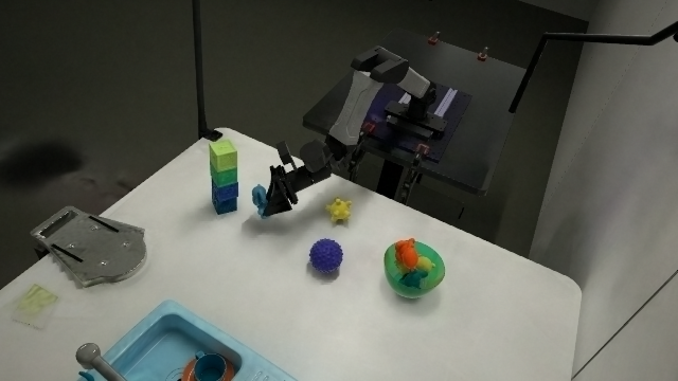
Please report the distance between the lens and pixel <166, 122>. Report lengths in inches. Roughly is fine. Answer: 109
At what distance from the camera does the purple ball at pixel <325, 258> appear (inches)? Roughly is fine. Answer: 46
Which one's nearer, pixel <224, 234> or the grey toy faucet at pixel <93, 360>? Answer: grey toy faucet at pixel <93, 360>
Find the distance between the blue toy at pixel <262, 202> and the camera. Report lengths in inches. Roughly is fine. Answer: 48
Could you tell me how far apart the green bowl at pixel <400, 288> and the grey toy faucet at pixel <93, 360> really are (inches)? Roughly is fine. Answer: 26
The green block at pixel <225, 175> closer than 60 inches to the lens? Write 1 for yes and 0 for no. Answer: 1
How far is it from the purple ball at pixel <325, 258> over to the blue toy at pixel <262, 202> (inches)? Roughly is fine. Answer: 9
From this vantage point, how far off is the yellow-green sheet at pixel <33, 304> (inches)? Roughly is fine. Answer: 41
